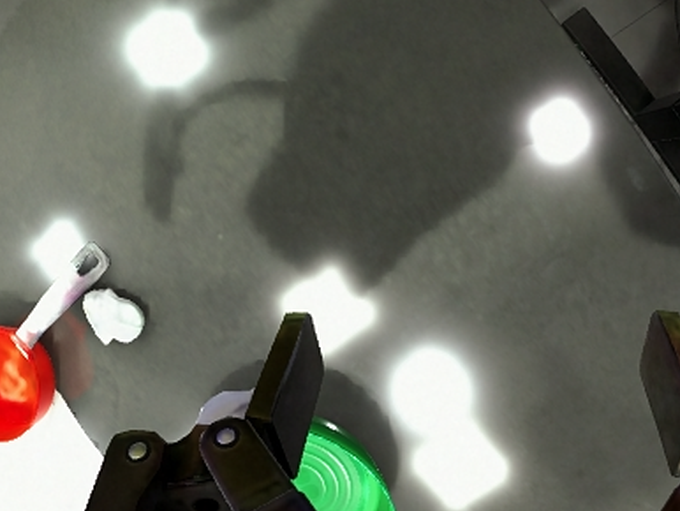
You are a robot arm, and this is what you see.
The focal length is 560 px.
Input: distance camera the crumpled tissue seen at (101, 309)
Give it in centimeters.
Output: Its depth is about 30.9 cm.
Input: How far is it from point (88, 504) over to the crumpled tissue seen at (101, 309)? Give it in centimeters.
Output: I get 23.6 cm.
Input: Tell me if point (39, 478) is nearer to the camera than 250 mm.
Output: Nope
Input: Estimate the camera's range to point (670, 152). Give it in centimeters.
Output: 99.7 cm, roughly.
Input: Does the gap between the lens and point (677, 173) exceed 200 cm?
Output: Nope
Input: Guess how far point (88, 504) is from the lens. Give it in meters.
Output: About 0.092 m.
